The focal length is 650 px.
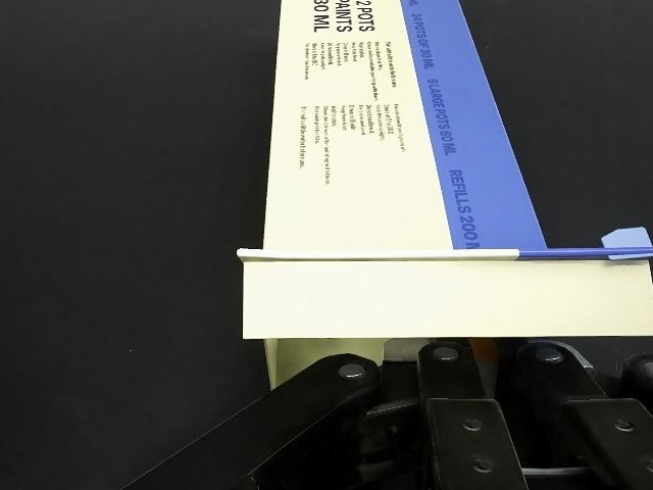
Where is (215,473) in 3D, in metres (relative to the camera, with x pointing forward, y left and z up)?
(0.093, 0.016, -0.033)

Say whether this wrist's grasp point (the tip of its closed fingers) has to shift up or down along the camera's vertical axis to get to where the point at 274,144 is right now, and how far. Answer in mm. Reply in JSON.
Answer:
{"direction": "up", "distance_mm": 50}

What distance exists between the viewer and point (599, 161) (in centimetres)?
25.7

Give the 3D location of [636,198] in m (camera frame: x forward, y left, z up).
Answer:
(0.241, -0.115, 0.017)

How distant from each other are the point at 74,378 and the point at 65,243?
2.29 inches

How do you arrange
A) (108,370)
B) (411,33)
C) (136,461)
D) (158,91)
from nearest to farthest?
(136,461), (108,370), (411,33), (158,91)

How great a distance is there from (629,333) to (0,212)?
21.5cm

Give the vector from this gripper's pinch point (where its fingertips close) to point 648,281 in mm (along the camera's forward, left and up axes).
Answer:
(-62, -21, 14)

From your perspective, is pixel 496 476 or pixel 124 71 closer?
pixel 496 476

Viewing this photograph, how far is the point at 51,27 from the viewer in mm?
341

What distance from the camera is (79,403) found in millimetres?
181

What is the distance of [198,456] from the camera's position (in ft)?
0.32

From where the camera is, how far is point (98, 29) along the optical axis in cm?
33.9

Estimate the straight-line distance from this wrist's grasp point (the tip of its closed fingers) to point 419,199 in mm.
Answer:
33

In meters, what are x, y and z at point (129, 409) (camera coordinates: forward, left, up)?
(0.179, 0.055, -0.046)

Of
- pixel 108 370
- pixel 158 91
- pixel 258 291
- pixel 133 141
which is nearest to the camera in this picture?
pixel 258 291

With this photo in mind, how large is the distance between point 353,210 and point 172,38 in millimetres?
204

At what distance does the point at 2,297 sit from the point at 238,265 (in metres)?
0.08

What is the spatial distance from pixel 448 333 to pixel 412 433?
0.03 m

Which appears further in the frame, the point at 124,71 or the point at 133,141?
the point at 124,71

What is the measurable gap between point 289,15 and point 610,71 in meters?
0.16

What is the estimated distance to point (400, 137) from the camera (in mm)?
195

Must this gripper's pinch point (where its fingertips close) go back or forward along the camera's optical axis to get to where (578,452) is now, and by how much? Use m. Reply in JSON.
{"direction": "back", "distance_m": 0.073}

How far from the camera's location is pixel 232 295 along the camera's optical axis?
20.9cm

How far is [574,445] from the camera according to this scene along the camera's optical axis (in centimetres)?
10.0

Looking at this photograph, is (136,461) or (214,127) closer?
(136,461)

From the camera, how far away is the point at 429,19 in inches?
9.81
